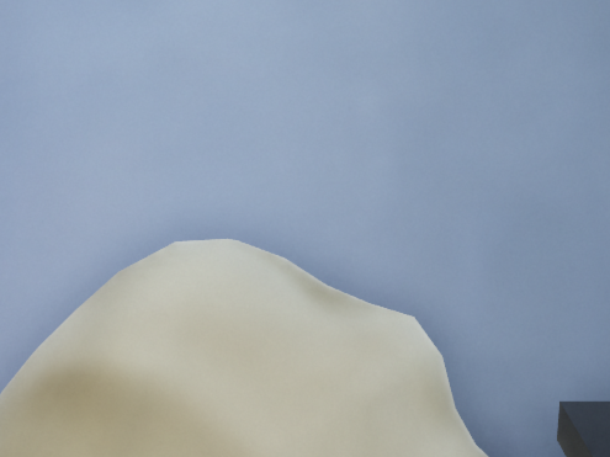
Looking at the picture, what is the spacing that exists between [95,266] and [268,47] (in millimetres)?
35

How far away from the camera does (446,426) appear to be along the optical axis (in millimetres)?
75

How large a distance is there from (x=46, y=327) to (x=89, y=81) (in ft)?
0.102

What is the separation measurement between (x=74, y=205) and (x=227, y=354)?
0.211ft

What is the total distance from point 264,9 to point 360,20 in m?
0.012

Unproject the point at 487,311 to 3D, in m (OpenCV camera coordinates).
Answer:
(0.021, 0.009, 0.126)

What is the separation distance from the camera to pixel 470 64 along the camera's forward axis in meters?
0.137

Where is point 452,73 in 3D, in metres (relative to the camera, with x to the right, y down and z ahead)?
(0.018, -0.019, 0.136)

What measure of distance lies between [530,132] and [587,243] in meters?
0.015

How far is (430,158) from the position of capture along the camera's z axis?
0.132 m

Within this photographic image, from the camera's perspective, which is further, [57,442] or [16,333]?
[16,333]

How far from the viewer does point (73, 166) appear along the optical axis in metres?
0.130

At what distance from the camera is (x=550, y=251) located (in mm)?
129

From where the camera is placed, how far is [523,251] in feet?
0.422

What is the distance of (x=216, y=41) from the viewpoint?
0.137m

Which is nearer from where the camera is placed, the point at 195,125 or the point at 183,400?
the point at 183,400

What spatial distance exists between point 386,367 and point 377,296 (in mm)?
54

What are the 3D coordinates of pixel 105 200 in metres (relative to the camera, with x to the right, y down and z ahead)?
(-0.023, -0.003, 0.129)

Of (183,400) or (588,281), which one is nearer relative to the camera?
(183,400)

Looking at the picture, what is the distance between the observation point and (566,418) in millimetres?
76

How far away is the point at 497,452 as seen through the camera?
0.396 feet
